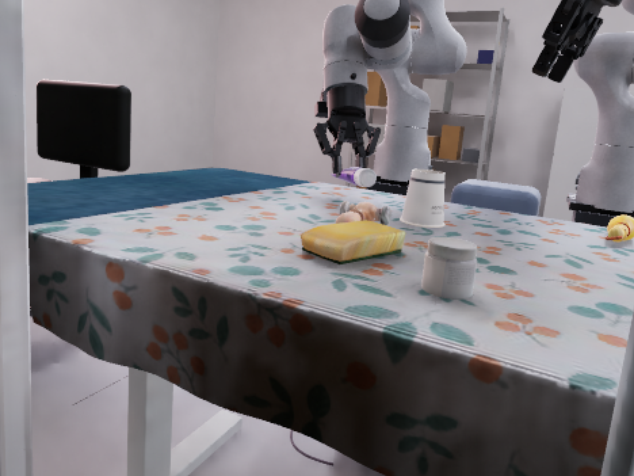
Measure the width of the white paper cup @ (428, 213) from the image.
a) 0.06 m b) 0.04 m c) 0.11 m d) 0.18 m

a

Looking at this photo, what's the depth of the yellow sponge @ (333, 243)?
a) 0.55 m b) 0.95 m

a

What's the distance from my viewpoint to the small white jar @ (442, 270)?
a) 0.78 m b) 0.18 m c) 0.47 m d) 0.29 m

c

